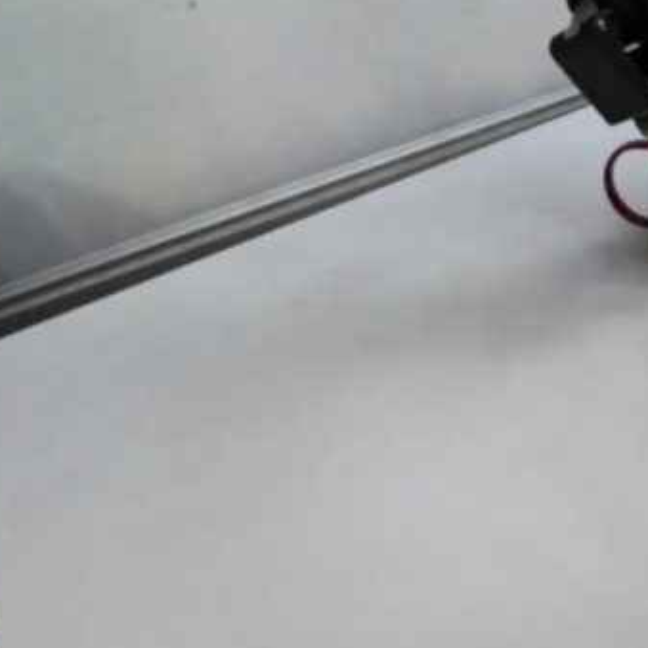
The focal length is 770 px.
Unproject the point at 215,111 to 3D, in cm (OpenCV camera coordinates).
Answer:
(-12.2, -24.3, 88.6)

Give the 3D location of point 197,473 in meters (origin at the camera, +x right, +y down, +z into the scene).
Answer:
(-0.062, 0.074, 0.396)

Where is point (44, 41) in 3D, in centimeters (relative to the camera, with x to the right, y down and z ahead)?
(-27.5, -28.2, 78.5)

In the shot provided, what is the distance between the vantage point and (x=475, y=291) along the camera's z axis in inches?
19.77

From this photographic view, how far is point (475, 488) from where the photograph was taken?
330 mm

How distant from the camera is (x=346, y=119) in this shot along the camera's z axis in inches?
38.12

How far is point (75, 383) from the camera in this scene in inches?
20.72

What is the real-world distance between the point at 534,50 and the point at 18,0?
0.685 metres

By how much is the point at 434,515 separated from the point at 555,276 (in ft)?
0.754

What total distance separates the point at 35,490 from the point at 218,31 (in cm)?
60.6

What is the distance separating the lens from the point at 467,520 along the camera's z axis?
314mm

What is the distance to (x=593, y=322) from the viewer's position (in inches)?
16.88

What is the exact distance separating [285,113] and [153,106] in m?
0.159

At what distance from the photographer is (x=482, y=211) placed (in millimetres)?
636

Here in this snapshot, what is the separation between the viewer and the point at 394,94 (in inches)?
39.03

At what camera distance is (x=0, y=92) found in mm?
780

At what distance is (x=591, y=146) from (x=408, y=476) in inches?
19.80

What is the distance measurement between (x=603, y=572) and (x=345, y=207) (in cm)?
51.1
